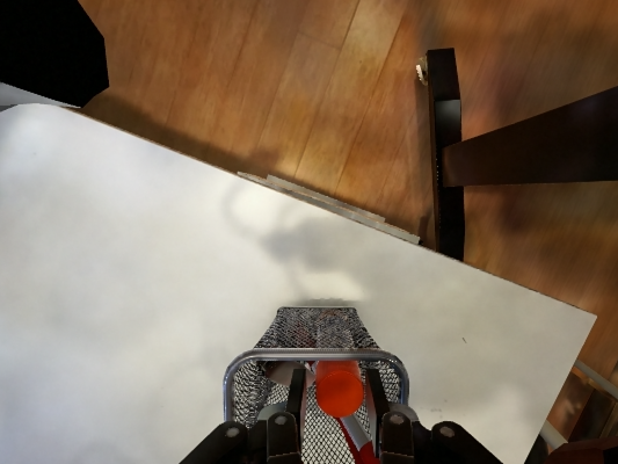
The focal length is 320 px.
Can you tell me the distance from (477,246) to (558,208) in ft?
0.94

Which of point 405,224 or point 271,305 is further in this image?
point 405,224

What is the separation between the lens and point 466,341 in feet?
0.90

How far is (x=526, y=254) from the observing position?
3.263 ft

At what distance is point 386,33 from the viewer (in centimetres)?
92.9

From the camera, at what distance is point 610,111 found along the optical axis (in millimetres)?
327

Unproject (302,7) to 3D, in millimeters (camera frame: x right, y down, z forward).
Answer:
(-17, -655, 929)

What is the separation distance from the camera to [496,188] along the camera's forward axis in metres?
0.97

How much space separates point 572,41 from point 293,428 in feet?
4.28

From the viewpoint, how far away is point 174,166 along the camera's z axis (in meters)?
0.27

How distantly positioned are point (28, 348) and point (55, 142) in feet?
0.58

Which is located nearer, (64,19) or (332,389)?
(64,19)

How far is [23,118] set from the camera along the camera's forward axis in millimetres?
264

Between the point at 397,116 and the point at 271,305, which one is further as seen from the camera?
the point at 397,116

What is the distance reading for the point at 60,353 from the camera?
287 mm

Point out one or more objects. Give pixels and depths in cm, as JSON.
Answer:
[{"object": "grey mesh organiser", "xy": [230, 392], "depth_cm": 16.8}]

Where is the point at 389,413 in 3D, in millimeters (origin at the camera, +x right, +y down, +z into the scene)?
(34, 77, 132)

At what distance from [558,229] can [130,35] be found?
144.2cm
